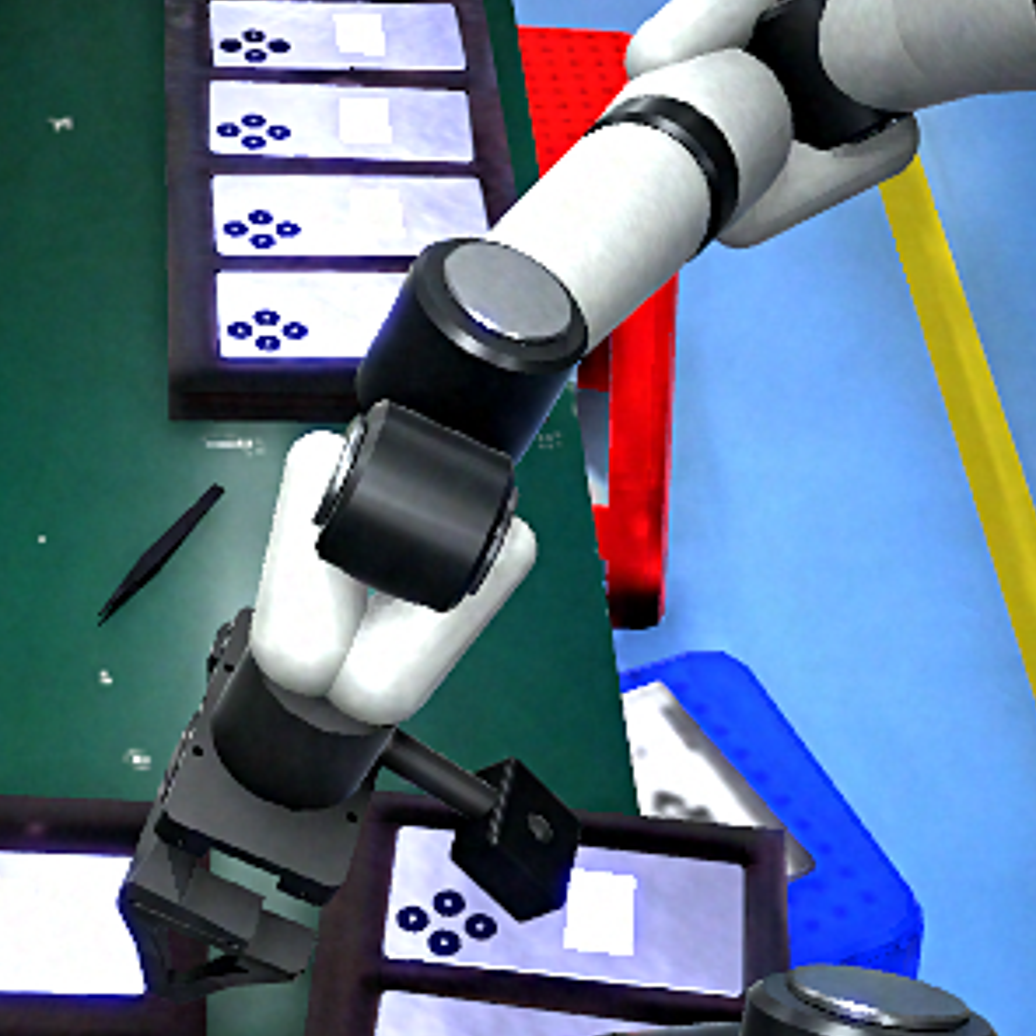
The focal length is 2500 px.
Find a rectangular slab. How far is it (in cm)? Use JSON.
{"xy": [306, 379], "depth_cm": 135.0}
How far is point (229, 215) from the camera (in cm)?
144.4
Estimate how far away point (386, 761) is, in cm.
85.0
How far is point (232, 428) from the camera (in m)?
1.347
